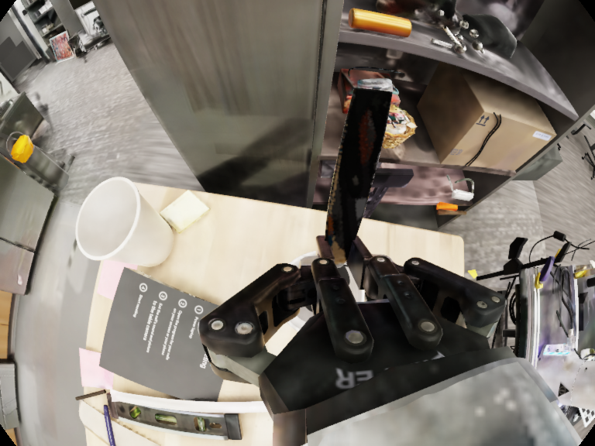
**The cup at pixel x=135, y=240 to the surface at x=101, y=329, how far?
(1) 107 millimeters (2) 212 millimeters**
(2) 212 millimeters

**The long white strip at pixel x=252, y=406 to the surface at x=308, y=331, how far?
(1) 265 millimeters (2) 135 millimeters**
(1) 265 millimeters

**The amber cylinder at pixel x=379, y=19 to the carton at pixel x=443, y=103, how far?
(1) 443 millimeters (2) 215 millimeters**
(1) 443 millimeters

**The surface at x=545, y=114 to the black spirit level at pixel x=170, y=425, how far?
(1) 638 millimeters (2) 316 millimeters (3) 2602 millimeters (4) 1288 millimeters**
(4) 1288 millimeters

